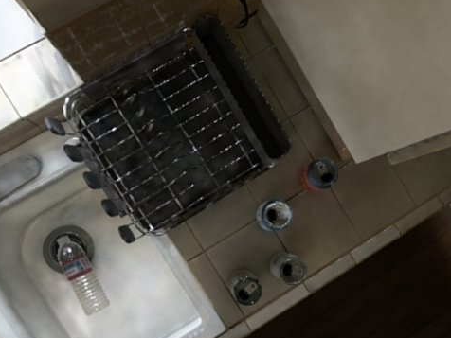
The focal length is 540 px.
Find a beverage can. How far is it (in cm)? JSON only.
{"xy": [242, 286], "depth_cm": 103.4}
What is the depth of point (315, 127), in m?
1.22
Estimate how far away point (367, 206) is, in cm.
123.6
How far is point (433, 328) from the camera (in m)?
2.22
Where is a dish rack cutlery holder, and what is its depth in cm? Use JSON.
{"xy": [215, 56], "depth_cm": 113.1}
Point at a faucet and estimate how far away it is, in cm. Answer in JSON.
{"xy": [12, 179], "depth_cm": 110.0}
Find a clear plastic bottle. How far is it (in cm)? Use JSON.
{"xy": [75, 257], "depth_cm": 127.3}
